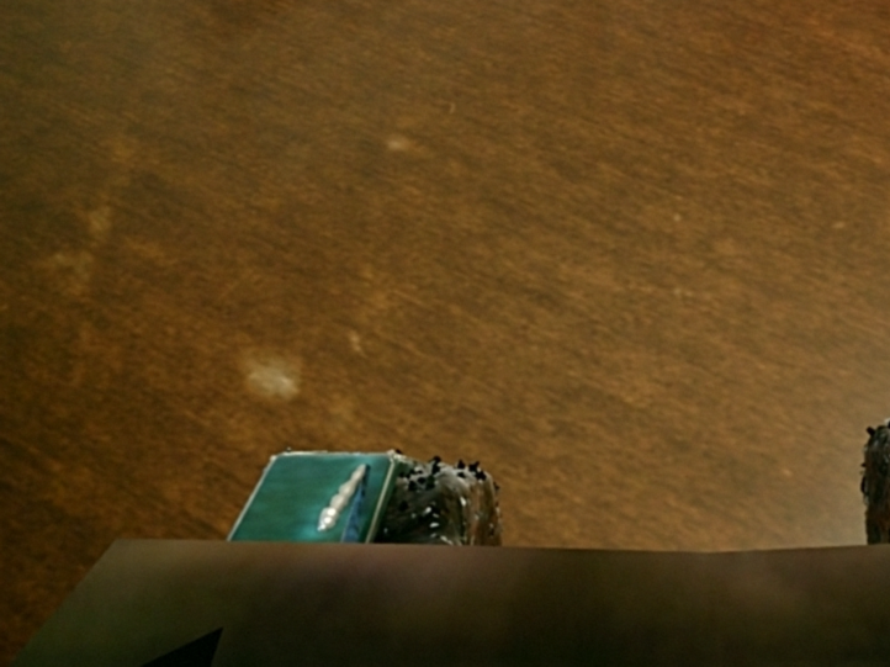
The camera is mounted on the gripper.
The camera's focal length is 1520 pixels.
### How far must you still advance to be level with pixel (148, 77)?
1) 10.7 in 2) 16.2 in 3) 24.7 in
1)

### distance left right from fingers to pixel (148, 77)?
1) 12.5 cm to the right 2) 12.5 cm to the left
2)

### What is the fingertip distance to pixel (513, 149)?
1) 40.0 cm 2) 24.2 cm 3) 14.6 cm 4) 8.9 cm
2)

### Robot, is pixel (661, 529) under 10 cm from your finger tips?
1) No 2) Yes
1)

